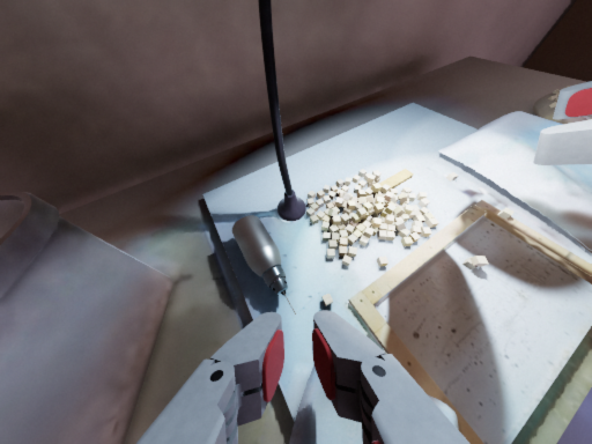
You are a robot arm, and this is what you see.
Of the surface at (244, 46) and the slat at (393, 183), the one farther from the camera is the surface at (244, 46).
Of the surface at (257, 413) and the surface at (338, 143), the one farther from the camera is the surface at (338, 143).
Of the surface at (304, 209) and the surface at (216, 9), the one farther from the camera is the surface at (216, 9).
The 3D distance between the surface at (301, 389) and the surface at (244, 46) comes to 65.6 centimetres.
